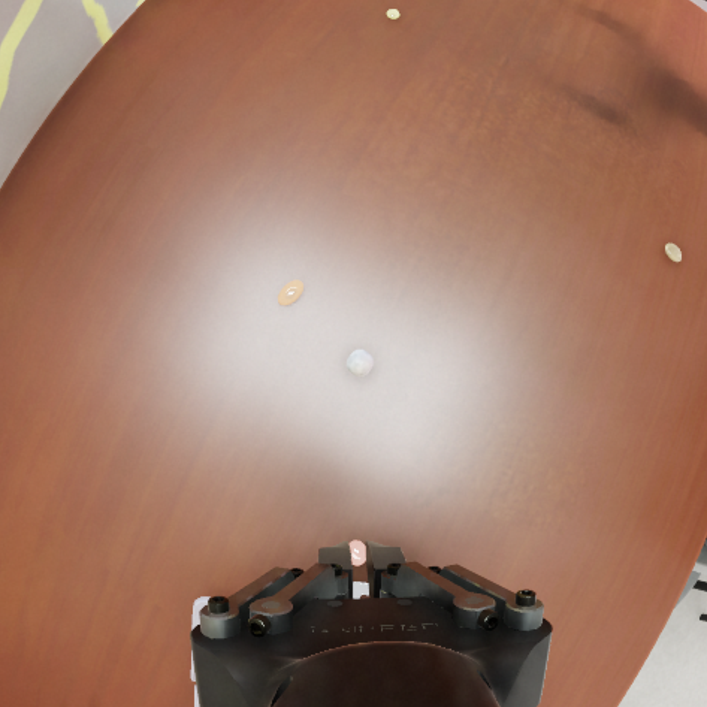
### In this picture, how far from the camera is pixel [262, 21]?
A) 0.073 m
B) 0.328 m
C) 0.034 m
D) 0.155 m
B

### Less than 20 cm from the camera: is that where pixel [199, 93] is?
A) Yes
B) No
B

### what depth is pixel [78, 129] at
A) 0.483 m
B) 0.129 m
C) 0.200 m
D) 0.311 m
D

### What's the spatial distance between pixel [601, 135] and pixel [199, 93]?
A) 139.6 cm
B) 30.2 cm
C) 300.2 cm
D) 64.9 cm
B

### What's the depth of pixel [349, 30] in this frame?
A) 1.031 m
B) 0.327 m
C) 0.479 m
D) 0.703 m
B

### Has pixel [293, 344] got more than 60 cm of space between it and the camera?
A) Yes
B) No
B

